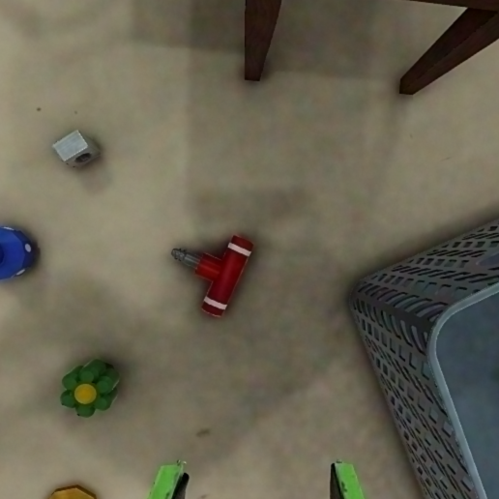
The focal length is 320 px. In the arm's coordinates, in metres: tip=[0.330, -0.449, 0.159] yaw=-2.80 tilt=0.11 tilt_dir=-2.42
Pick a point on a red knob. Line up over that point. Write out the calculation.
Red knob: pixel (223, 273)
Spot straight below the gripper: (245, 351)
Offset right in the picture ≈ -0.017 m
Offset up in the picture ≈ 0.070 m
Picture right, in the arm's axes = (cos(yaw), sin(yaw)) = (cos(-2.80), sin(-2.80)) = (-0.942, -0.335)
Picture up, in the arm's axes = (-sin(yaw), cos(yaw)) = (0.335, -0.942)
Move = offset right × picture right + offset up × picture up = -0.017 × (-0.942, -0.335) + 0.070 × (0.335, -0.942) = (0.039, -0.060) m
Goal = tip + move = (0.330, -0.449) + (0.039, -0.060) = (0.369, -0.509) m
Length of the move = √(0.039² + (-0.060)²) = 0.072 m
Lined up before moving (within 0.02 m)? 0.072 ≥ 0.02, so no
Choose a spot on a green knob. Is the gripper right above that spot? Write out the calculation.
Green knob: pixel (83, 393)
Spot straight below the gripper: (245, 351)
Offset right in the picture ≈ -0.116 m
Offset up in the picture ≈ -0.013 m
Picture right, in the arm's axes = (cos(yaw), sin(yaw)) = (cos(-2.80), sin(-2.80)) = (-0.942, -0.335)
Picture up, in the arm's axes = (-sin(yaw), cos(yaw)) = (0.335, -0.942)
Move = offset right × picture right + offset up × picture up = -0.116 × (-0.942, -0.335) + (-0.013) × (0.335, -0.942) = (0.105, 0.051) m
Goal = tip + move = (0.330, -0.449) + (0.105, 0.051) = (0.435, -0.398) m
Length of the move = √(0.105² + 0.051²) = 0.117 m
Lined up (within 0.02 m)? 0.117 ≥ 0.02, so no
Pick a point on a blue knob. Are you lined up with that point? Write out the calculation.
Blue knob: pixel (2, 255)
Spot straight below the gripper: (245, 351)
Offset right in the picture ≈ -0.168 m
Offset up in the picture ≈ 0.084 m
Picture right, in the arm's axes = (cos(yaw), sin(yaw)) = (cos(-2.80), sin(-2.80)) = (-0.942, -0.335)
Picture up, in the arm's axes = (-sin(yaw), cos(yaw)) = (0.335, -0.942)
Move = offset right × picture right + offset up × picture up = -0.168 × (-0.942, -0.335) + 0.084 × (0.335, -0.942) = (0.186, -0.023) m
Goal = tip + move = (0.330, -0.449) + (0.186, -0.023) = (0.516, -0.472) m
Length of the move = √(0.186² + (-0.023)²) = 0.187 m
Lined up (within 0.02 m)? 0.187 ≥ 0.02, so no
